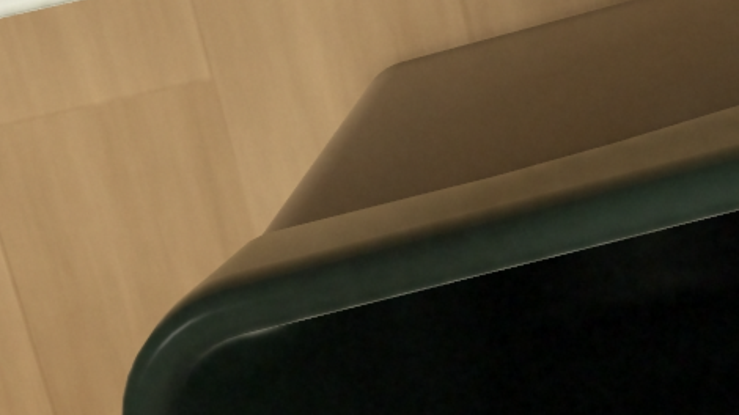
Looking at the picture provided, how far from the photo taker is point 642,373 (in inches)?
43.17

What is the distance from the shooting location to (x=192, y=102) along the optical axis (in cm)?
113.8

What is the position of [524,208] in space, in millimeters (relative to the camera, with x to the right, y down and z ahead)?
(56, 0, 554)

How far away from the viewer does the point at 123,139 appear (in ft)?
3.768

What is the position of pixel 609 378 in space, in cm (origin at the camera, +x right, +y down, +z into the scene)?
(17.1, 12.1, 110.2)

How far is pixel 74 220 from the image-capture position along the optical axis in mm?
1169

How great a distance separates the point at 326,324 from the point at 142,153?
470 mm

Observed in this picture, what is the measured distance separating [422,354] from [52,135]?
1.370 feet

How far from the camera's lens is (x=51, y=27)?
1127 millimetres

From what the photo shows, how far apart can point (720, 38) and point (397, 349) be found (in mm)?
244

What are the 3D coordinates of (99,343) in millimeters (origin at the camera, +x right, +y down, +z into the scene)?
(-208, 105, 1197)

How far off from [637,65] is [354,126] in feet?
0.554

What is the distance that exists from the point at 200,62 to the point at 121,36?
60mm

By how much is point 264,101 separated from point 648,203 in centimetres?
62.5

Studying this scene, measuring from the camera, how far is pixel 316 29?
111.7 cm

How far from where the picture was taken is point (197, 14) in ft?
3.670

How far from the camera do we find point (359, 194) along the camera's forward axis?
701 mm

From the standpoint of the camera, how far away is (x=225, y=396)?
2.012 feet
